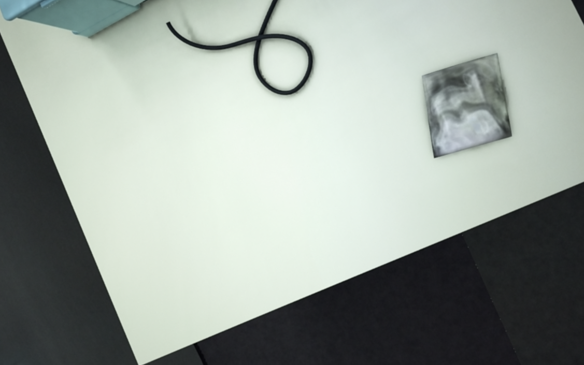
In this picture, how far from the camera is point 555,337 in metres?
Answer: 1.74 metres
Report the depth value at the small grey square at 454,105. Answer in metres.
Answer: 1.01 metres
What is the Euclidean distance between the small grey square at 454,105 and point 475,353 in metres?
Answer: 1.01 metres
